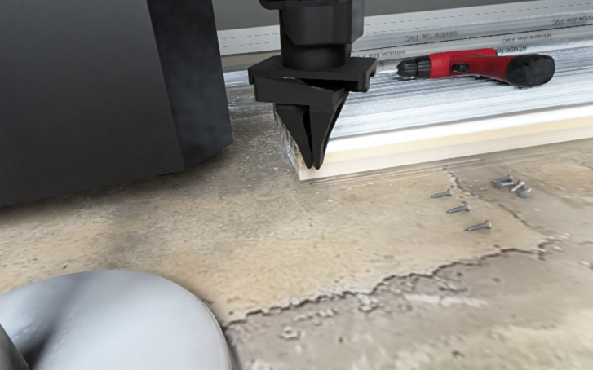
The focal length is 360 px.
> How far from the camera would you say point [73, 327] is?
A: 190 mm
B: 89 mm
A
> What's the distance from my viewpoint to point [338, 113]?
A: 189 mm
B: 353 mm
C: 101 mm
B
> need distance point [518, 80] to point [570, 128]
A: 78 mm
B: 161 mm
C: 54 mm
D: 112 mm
D
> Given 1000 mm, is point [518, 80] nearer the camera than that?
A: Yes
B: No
A
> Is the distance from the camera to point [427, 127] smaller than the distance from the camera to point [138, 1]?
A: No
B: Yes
A
